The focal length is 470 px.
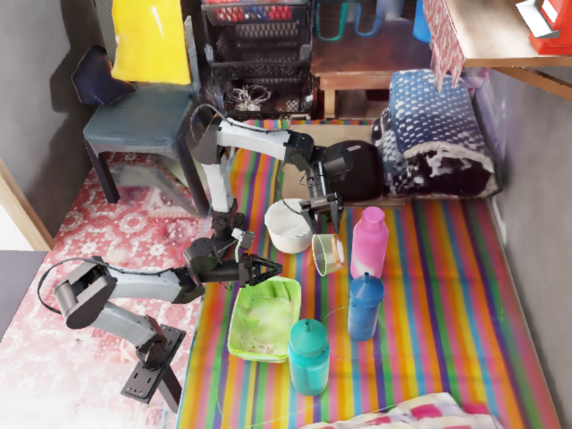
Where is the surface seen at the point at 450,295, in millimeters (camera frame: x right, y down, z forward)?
(483, 237, 1365)

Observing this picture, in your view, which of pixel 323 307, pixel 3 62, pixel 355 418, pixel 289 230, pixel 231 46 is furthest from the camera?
pixel 231 46

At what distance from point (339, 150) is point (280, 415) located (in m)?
0.670

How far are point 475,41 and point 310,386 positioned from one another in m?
0.855

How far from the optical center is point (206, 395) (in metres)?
1.192

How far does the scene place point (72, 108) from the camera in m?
2.164

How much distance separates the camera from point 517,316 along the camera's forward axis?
131.1 centimetres

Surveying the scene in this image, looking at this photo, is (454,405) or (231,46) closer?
(454,405)

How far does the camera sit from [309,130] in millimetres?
1911

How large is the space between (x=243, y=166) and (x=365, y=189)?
1.588 feet

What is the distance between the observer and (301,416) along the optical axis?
1.144m

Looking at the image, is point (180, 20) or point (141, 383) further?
point (180, 20)

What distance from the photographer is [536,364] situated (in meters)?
1.212

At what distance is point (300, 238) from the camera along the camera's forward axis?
55.75 inches

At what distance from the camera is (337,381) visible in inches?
47.26

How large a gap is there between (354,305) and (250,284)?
26.5 centimetres

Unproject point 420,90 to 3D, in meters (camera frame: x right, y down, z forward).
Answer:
(0.466, -0.429, 1.613)
